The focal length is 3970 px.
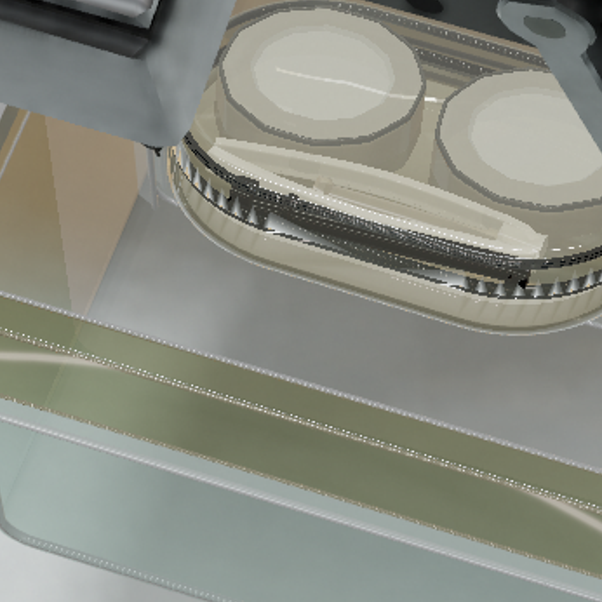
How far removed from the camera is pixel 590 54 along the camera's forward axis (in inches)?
16.77

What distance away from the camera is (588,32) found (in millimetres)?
419

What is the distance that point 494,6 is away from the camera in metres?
0.436

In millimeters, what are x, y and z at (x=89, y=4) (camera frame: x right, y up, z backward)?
(-15, 21, -275)

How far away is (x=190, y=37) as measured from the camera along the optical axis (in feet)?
0.948

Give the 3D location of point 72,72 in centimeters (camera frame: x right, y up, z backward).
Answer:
(-1.7, 1.7, -28.7)

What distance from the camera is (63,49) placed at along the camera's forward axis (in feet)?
0.927

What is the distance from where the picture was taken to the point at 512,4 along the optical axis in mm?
419

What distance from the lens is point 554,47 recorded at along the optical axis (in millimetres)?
425

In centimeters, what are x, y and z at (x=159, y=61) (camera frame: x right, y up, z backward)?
(-1.0, 1.7, -28.2)

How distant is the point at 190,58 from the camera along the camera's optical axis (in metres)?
0.291

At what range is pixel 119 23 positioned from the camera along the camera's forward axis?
279 millimetres
